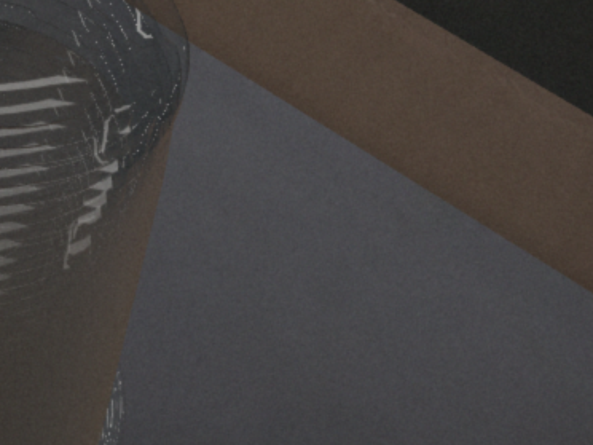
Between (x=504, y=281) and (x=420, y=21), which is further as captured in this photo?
(x=420, y=21)

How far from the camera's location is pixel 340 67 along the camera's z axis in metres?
0.460

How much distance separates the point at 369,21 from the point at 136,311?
215mm

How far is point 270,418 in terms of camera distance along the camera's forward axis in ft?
1.046

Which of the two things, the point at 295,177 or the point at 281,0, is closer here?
the point at 295,177

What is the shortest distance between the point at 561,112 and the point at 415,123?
7.9 centimetres

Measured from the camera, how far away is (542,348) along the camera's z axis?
373mm

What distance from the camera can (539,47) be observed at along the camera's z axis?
1650 millimetres

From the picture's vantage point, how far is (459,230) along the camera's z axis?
39.6cm

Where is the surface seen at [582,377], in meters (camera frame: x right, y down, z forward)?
(0.095, 0.052, 0.370)

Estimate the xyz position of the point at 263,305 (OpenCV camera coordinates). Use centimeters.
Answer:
(-1.0, 2.6, 34.4)

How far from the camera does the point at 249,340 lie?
334 mm

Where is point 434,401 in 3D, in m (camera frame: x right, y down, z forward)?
(0.043, 0.056, 0.343)

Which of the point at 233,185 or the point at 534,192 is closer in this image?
the point at 233,185

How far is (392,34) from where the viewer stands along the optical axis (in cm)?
48.8

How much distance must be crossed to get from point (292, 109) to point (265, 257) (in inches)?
2.93

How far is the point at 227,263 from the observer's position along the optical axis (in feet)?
1.148

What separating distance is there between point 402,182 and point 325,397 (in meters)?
0.103

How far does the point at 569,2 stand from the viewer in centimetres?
175.9

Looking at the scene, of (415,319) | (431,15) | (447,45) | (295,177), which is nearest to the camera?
(415,319)

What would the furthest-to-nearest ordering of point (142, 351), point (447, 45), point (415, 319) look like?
point (447, 45)
point (415, 319)
point (142, 351)

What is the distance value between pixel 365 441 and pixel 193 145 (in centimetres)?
12.0

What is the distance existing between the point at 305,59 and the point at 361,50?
0.099 feet
